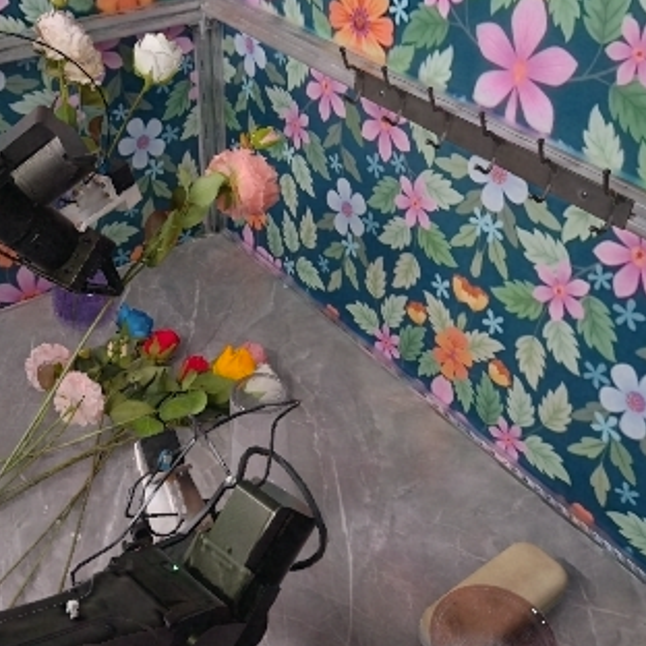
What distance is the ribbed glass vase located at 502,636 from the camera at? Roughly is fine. The ribbed glass vase located at 502,636 sits about 62 centimeters away.
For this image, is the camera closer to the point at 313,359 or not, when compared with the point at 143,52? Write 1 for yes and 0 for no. 0
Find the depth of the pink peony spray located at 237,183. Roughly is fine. Approximately 87 centimeters.
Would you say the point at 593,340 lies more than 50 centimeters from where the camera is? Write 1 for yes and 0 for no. 1
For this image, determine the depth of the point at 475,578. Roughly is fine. Looks like 82 centimeters.
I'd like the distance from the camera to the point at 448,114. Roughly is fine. 89 centimeters, roughly.
